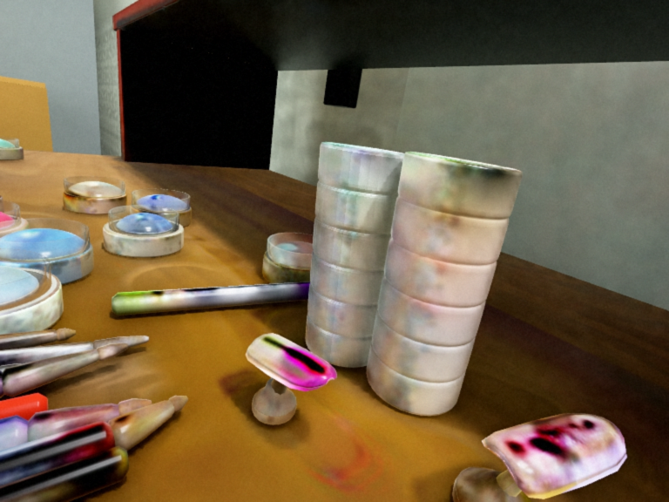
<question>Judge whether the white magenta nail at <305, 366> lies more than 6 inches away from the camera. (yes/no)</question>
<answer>No</answer>
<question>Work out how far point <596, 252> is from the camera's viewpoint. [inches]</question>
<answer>11.5 inches from the camera.</answer>
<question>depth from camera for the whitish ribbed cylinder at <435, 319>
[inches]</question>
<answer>Around 3.8 inches.</answer>
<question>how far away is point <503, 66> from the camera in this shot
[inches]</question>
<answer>It's roughly 13.2 inches from the lens.</answer>
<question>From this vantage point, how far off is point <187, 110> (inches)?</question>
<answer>Depth: 18.8 inches.</answer>
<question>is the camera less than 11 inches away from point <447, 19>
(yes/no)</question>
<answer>Yes</answer>
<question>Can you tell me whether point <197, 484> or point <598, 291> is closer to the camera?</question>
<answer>Point <197, 484> is closest.</answer>
